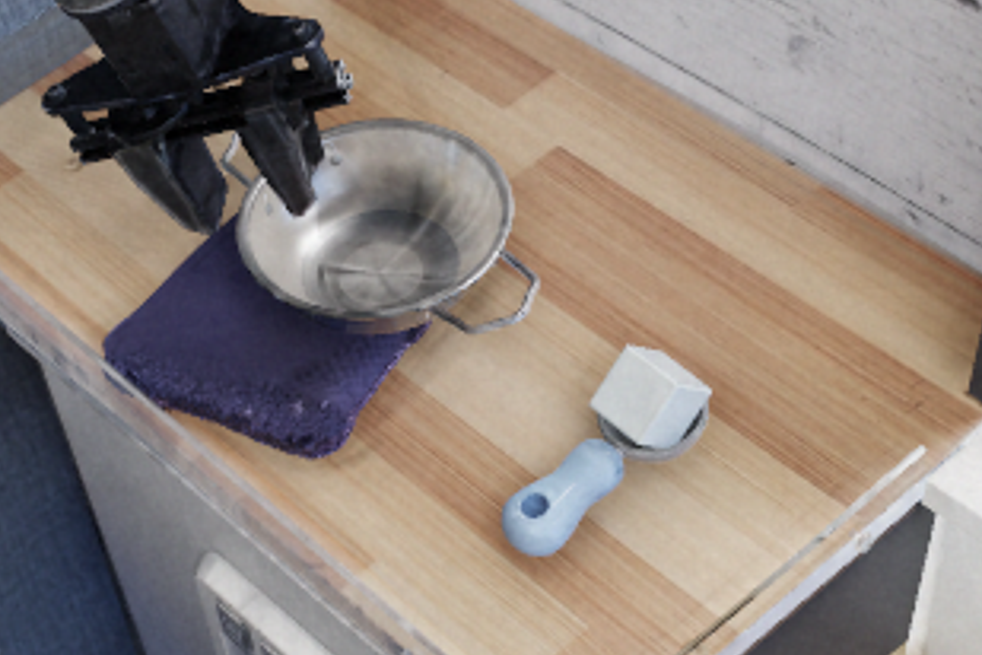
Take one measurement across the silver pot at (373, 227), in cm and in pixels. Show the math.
Real size ~ 9.7 cm
Edge pixels: (235, 227), (511, 227)
Apparent size = 511 - 235 = 276 px
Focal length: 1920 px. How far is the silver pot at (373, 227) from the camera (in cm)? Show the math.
Distance = focal length * real size / apparent size = 1920 * 9.7 / 276 = 67.5 cm
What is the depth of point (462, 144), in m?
0.691
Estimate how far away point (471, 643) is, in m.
0.617
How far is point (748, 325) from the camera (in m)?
0.678
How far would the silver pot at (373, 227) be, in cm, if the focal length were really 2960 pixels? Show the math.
Distance = focal length * real size / apparent size = 2960 * 9.7 / 276 = 104.0 cm
